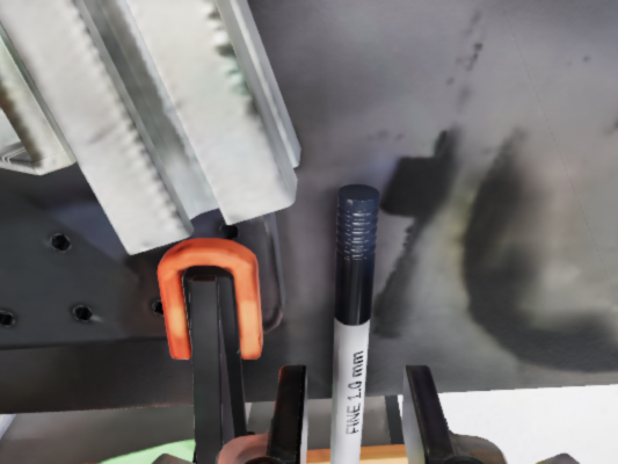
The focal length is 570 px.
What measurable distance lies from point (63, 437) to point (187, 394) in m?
0.328

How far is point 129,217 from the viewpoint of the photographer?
4.91 inches

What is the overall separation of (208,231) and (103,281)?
0.038 meters

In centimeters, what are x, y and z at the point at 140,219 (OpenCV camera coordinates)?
(-3.6, -0.3, 12.5)

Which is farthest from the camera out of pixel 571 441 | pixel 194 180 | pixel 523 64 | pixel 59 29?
pixel 571 441

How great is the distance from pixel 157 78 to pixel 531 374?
6.49 inches

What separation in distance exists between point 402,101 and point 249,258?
6.3cm

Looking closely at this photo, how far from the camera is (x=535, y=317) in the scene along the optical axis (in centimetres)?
19.6

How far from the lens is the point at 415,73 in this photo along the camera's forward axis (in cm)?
16.0

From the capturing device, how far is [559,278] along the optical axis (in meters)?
0.189

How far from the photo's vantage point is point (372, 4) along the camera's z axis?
15.2cm

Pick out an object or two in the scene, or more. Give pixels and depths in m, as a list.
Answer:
- marker [346, 369]: 0.193 m

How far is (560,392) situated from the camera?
112.5cm

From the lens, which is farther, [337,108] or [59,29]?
[337,108]

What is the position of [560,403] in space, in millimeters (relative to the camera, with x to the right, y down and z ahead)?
(509, 346, 1138)

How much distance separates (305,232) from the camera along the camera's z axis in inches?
7.22

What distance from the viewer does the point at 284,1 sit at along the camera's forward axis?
153 mm

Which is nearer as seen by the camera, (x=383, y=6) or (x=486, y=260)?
(x=383, y=6)
